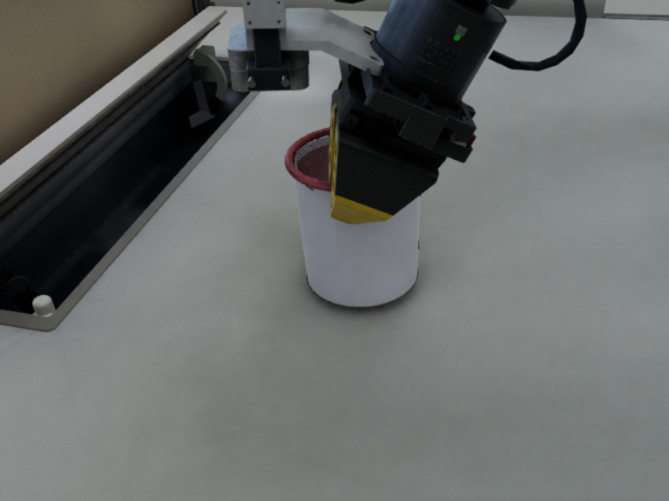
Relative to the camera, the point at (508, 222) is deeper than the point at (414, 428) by 160 mm.
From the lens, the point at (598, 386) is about 414 mm away.
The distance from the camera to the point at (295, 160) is 458 mm.
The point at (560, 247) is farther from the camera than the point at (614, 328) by 73 mm.
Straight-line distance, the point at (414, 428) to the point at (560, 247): 206 mm.
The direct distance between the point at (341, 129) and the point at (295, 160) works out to 90 mm.
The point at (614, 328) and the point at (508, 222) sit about 133 mm from each other.
